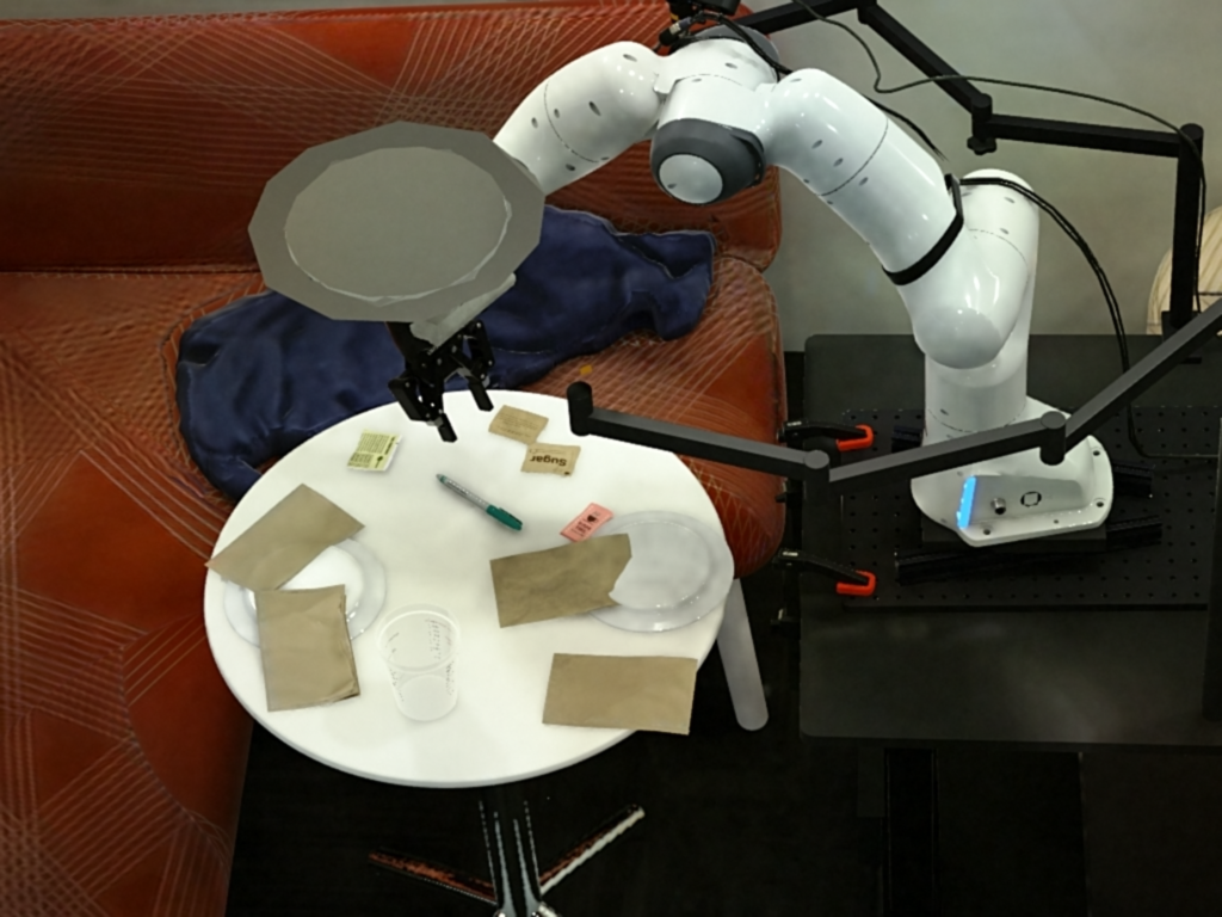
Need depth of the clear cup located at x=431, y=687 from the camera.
4.41 meters
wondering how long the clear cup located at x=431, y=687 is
0.13 meters
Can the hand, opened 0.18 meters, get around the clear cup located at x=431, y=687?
Yes
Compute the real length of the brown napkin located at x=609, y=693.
0.16 meters
